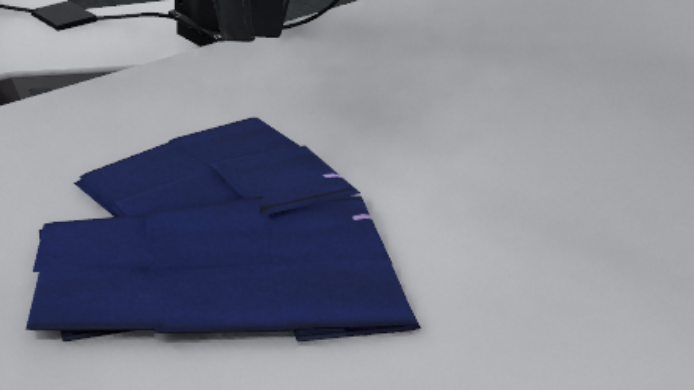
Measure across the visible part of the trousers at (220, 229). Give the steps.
Actual size ≈ 23.9 cm
Edge pixels: (42, 229), (376, 229)
Size in the image = 376 - 42 = 334 px
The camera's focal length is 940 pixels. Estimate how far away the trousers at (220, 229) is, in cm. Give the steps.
Distance from the camera = focal length · actual size / size in the image = 940 · 23.9 / 334 = 67.3 cm
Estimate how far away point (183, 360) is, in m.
0.58
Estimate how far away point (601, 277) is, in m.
0.66
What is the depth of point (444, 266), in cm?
66.7
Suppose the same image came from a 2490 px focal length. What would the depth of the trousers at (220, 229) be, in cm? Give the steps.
Distance from the camera = focal length · actual size / size in the image = 2490 · 23.9 / 334 = 178.2 cm
